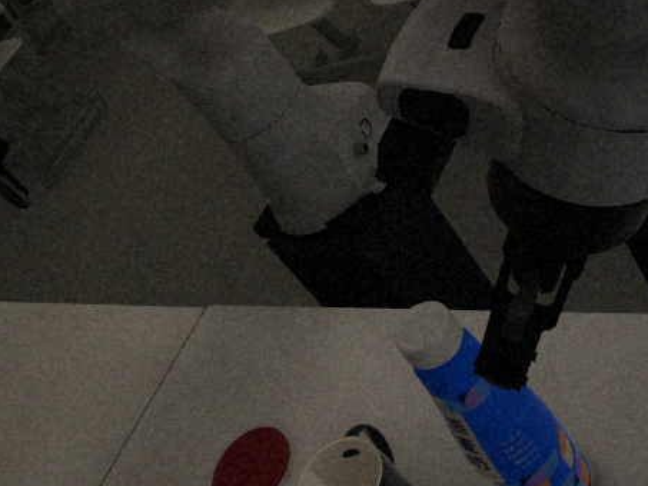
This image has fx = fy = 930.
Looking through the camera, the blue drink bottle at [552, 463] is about 24.8 in away.
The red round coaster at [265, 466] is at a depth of 34.7 in.
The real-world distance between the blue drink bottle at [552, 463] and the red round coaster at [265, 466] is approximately 13.2 in.
